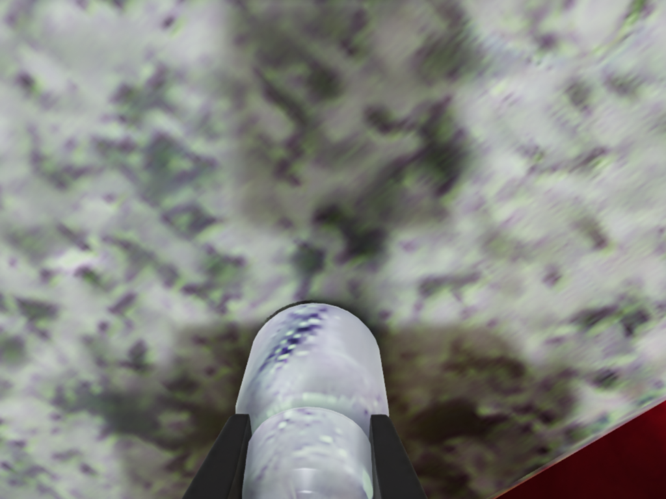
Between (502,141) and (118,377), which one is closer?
(502,141)

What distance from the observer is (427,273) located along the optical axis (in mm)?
140

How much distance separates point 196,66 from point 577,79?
0.226 ft

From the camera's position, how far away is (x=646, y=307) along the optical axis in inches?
5.62

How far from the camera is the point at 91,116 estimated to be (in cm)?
12.6

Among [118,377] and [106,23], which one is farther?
[118,377]

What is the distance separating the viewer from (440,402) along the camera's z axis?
0.507 ft

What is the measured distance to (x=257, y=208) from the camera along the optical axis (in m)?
0.13

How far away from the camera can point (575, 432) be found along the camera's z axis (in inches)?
6.22

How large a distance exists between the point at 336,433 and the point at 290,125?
5.6 cm

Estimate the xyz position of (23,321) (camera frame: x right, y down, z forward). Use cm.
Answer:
(-6.7, 1.6, 14.6)

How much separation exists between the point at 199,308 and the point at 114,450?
47mm

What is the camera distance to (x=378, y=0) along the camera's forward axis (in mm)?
116

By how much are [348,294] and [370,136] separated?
3.5 centimetres

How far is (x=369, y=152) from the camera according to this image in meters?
0.13

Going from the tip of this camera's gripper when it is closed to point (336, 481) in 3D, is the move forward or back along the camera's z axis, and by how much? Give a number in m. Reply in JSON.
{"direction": "back", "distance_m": 0.018}

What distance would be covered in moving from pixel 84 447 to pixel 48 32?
9.7cm

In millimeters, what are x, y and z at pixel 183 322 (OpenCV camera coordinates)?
(-32, 16, 146)

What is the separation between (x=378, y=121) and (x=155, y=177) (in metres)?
0.04

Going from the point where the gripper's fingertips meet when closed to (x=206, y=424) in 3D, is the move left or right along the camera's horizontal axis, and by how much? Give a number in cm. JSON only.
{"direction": "left", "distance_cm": 2.6}

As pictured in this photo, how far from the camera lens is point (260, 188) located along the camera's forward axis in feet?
0.43

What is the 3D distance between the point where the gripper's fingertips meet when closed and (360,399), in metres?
0.01

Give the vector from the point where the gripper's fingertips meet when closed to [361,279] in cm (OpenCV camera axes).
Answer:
(1.0, -2.7, 1.7)

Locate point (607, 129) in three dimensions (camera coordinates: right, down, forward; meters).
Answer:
(0.051, -0.022, 0.126)
